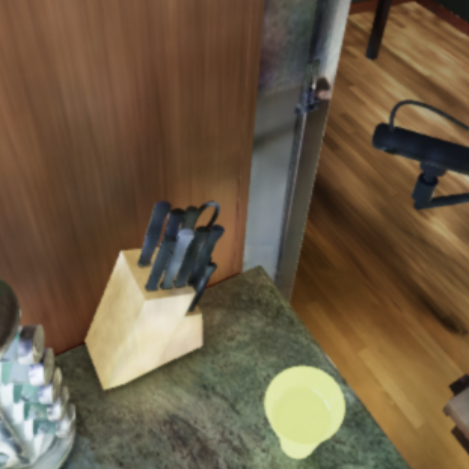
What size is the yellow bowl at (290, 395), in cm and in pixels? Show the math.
Real size ≈ 11.6 cm
Edges: (286, 369), (323, 441)
Size in the image = √((323 − 286)² + (441 − 369)²) = 81 px
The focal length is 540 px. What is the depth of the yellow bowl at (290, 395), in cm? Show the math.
Depth = focal length × real size ÷ size in the image = 540 × 11.6 ÷ 81 = 77.3 cm
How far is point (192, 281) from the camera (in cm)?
84.6
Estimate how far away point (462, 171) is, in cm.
67.7
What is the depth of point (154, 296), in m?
0.80
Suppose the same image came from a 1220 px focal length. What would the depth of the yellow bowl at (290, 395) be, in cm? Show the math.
Depth = focal length × real size ÷ size in the image = 1220 × 11.6 ÷ 81 = 174.7 cm
